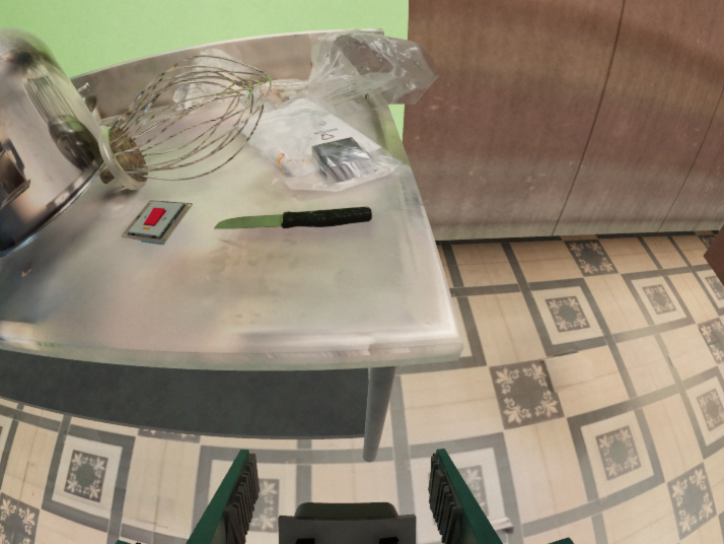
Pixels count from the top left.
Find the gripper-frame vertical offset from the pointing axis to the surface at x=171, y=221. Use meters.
up 0.130 m
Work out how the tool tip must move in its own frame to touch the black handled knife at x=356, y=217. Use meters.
right 0.020 m; up 0.132 m; forward 0.336 m
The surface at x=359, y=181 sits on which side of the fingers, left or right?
right
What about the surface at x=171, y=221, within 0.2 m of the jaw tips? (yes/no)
no
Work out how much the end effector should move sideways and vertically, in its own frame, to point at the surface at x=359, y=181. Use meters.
right 0.028 m; up 0.191 m
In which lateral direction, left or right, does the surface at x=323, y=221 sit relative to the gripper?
left
